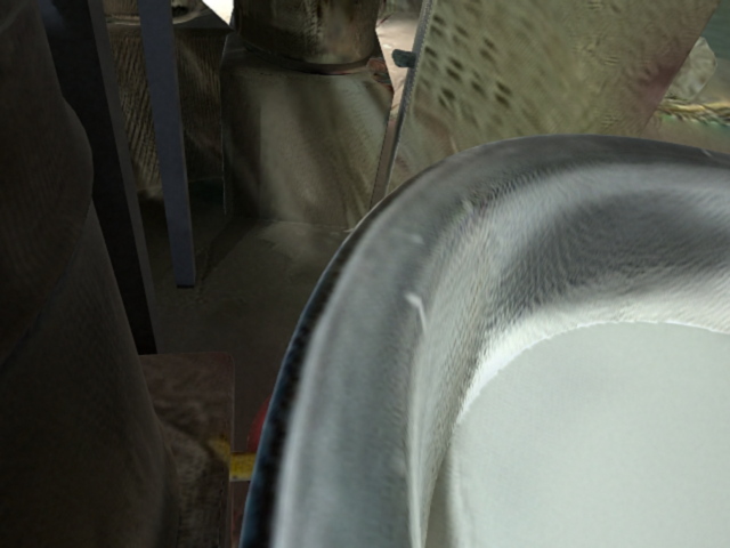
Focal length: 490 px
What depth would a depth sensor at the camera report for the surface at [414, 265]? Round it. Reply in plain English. Around 0.14 metres.
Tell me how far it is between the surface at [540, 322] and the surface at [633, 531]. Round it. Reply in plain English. I'd say 0.10 metres.
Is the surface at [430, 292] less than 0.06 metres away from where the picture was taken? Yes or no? no
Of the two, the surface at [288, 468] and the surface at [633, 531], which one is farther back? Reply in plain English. The farther one is the surface at [633, 531].
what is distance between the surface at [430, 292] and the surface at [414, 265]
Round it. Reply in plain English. Somewhere around 0.01 metres.
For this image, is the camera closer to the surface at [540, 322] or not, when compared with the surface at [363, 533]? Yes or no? no
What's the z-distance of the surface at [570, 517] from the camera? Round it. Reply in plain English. 0.21 metres from the camera.
